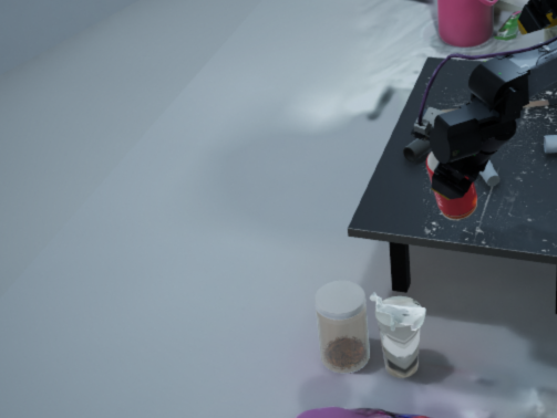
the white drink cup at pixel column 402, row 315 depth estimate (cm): 239
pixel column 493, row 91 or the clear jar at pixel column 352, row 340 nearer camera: pixel column 493, row 91
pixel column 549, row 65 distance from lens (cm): 209
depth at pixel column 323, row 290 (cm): 245
